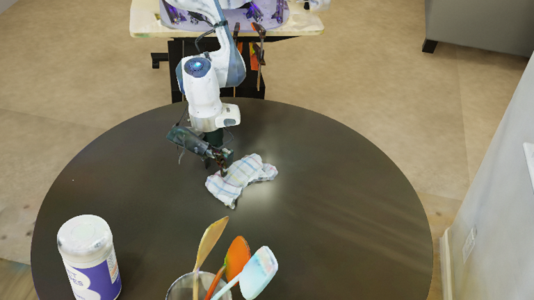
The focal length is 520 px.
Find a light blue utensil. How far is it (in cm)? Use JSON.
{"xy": [251, 277], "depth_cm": 103.9}
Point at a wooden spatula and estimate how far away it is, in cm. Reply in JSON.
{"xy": [213, 237], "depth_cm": 107.3}
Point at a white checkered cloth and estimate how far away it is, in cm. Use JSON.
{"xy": [223, 187], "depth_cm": 149.4}
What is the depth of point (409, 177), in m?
2.66
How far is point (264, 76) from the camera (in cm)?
324.2
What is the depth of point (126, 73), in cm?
316.8
